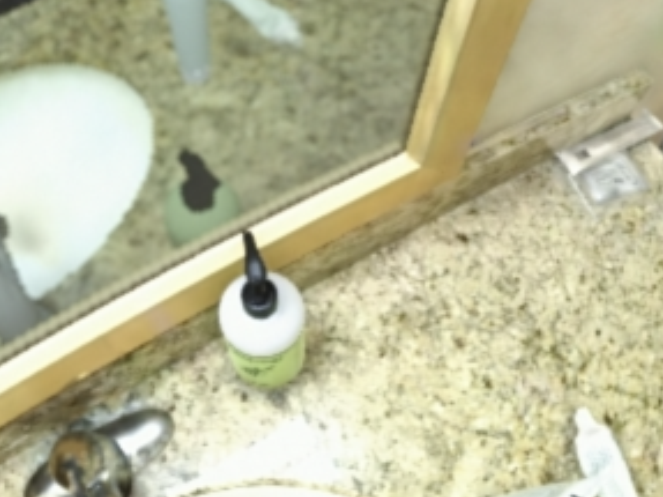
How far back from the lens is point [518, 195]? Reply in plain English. That's 68.4 cm.
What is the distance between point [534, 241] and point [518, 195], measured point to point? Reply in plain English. About 5.9 cm.
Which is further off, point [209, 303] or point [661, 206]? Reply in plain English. Point [661, 206] is further away.
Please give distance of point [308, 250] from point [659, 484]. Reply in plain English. It's about 41.1 cm.
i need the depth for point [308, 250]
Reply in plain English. 54.3 cm, roughly.
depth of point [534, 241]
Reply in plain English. It's roughly 65.8 cm from the lens.
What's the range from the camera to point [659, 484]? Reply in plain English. Approximately 54.1 cm.
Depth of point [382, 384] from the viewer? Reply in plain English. 58.0 cm, roughly.
